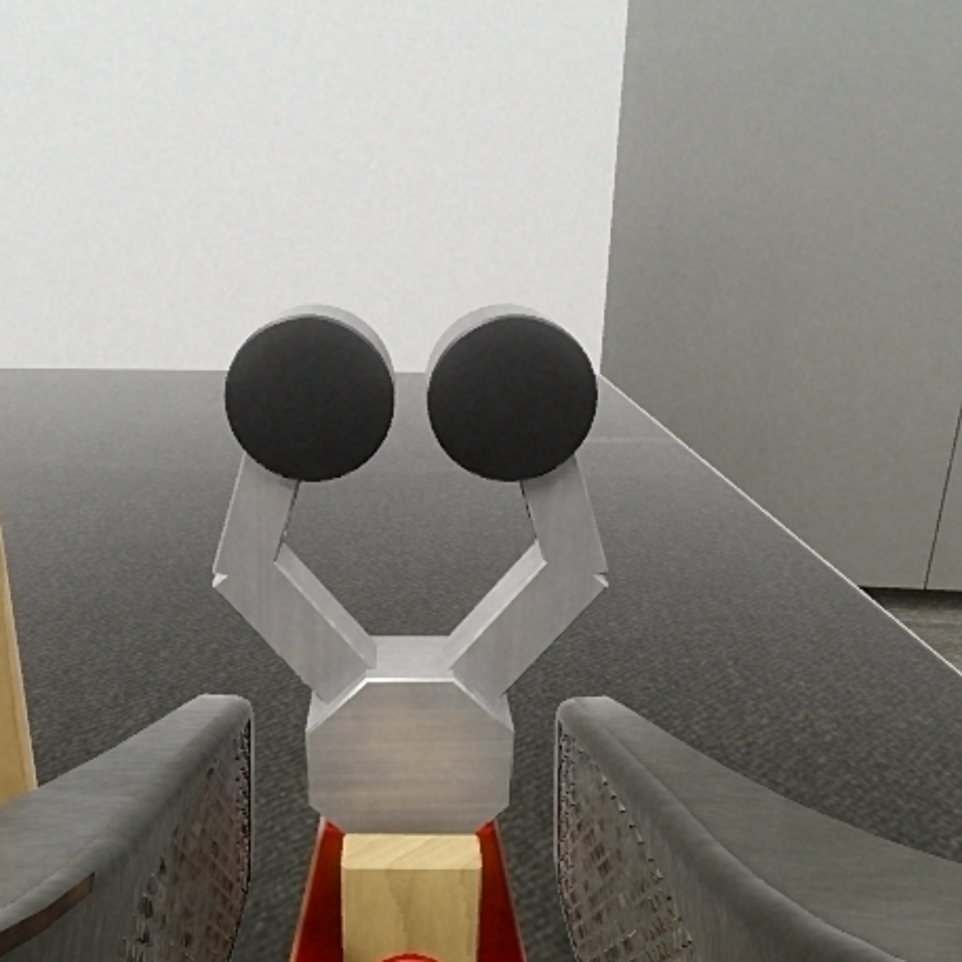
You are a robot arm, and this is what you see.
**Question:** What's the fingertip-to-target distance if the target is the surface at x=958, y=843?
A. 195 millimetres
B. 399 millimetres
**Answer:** A

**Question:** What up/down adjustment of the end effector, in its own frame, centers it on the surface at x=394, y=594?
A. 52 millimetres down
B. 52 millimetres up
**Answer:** A

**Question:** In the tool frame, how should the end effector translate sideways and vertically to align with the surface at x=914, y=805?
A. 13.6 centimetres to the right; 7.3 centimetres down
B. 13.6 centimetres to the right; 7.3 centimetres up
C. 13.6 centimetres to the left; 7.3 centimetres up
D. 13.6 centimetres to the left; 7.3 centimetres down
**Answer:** A

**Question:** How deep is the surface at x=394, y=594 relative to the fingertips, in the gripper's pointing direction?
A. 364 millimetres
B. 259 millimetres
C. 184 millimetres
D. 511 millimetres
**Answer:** B

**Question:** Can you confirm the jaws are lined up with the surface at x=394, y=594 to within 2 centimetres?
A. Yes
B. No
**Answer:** B

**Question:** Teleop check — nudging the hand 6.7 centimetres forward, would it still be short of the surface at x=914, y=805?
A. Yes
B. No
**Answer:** A

